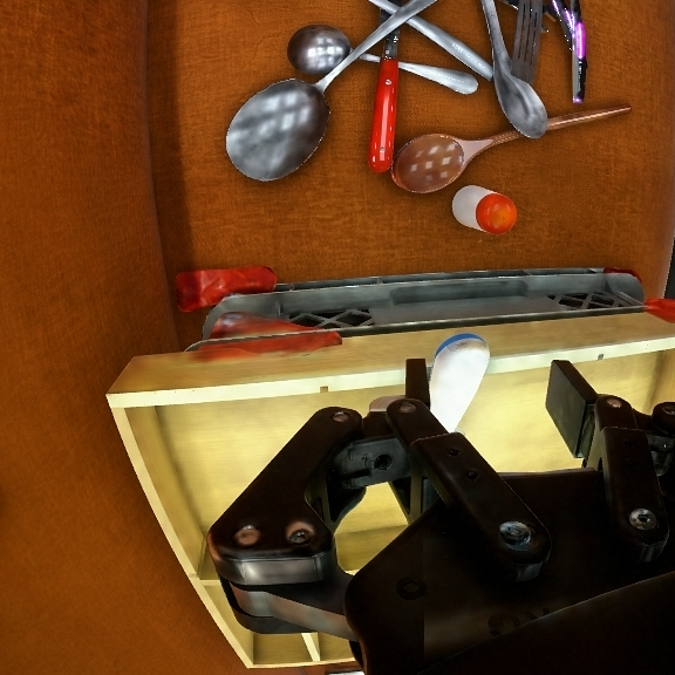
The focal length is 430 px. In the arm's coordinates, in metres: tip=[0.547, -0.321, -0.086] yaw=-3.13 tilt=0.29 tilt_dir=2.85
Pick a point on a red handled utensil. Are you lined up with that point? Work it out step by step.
Red handled utensil: at (388, 104)
Going straight down, the gripper lands at: (474, 367)
Offset right in the picture ≈ 0.003 m
Offset up in the picture ≈ 0.122 m
Picture right, in the arm's axes = (cos(yaw), sin(yaw)) = (cos(-3.13), sin(-3.13)) = (-1.000, -0.012)
Picture up, in the arm's axes = (-sin(yaw), cos(yaw)) = (0.012, -1.000)
Move = offset right × picture right + offset up × picture up = 0.003 × (-1.000, -0.012) + 0.122 × (0.012, -1.000) = (-0.002, -0.122) m
Goal = tip + move = (0.547, -0.321) + (-0.002, -0.122) = (0.545, -0.443) m
Length of the move = √((-0.002)² + (-0.122)²) = 0.122 m
Lined up (within 0.02 m)? 0.122 ≥ 0.02, so no
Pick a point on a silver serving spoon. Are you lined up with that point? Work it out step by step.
Silver serving spoon: at (270, 120)
Going straight down, the gripper lands at: (474, 367)
Offset right in the picture ≈ -0.080 m
Offset up in the picture ≈ 0.116 m
Picture right, in the arm's axes = (cos(yaw), sin(yaw)) = (cos(-3.13), sin(-3.13)) = (-1.000, -0.012)
Picture up, in the arm's axes = (-sin(yaw), cos(yaw)) = (0.012, -1.000)
Move = offset right × picture right + offset up × picture up = -0.080 × (-1.000, -0.012) + 0.116 × (0.012, -1.000) = (0.081, -0.115) m
Goal = tip + move = (0.547, -0.321) + (0.081, -0.115) = (0.628, -0.436) m
Length of the move = √(0.081² + (-0.115)²) = 0.141 m
Lined up (within 0.02 m)? 0.141 ≥ 0.02, so no
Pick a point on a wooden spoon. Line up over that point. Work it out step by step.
Wooden spoon: at (436, 164)
Going straight down, the gripper lands at: (474, 367)
Offset right in the picture ≈ 0.043 m, ignoring height (the point only appears left of the landing spot because of the viewpoint)
Offset up in the picture ≈ 0.079 m
Picture right, in the arm's axes = (cos(yaw), sin(yaw)) = (cos(-3.13), sin(-3.13)) = (-1.000, -0.012)
Picture up, in the arm's axes = (-sin(yaw), cos(yaw)) = (0.012, -1.000)
Move = offset right × picture right + offset up × picture up = 0.043 × (-1.000, -0.012) + 0.079 × (0.012, -1.000) = (-0.042, -0.080) m
Goal = tip + move = (0.547, -0.321) + (-0.042, -0.080) = (0.505, -0.401) m
Length of the move = √((-0.042)² + (-0.080)²) = 0.090 m
Lined up to begin with (within 0.02 m)? 0.090 ≥ 0.02, so no
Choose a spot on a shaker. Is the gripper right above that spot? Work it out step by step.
Shaker: at (481, 202)
Going straight down, the gripper lands at: (474, 367)
Offset right in the picture ≈ 0.060 m
Offset up in the picture ≈ 0.053 m
Picture right, in the arm's axes = (cos(yaw), sin(yaw)) = (cos(-3.13), sin(-3.13)) = (-1.000, -0.012)
Picture up, in the arm's axes = (-sin(yaw), cos(yaw)) = (0.012, -1.000)
Move = offset right × picture right + offset up × picture up = 0.060 × (-1.000, -0.012) + 0.053 × (0.012, -1.000) = (-0.059, -0.054) m
Goal = tip + move = (0.547, -0.321) + (-0.059, -0.054) = (0.488, -0.375) m
Length of the move = √((-0.059)² + (-0.054)²) = 0.080 m
Lined up (within 0.02 m)? 0.080 ≥ 0.02, so no
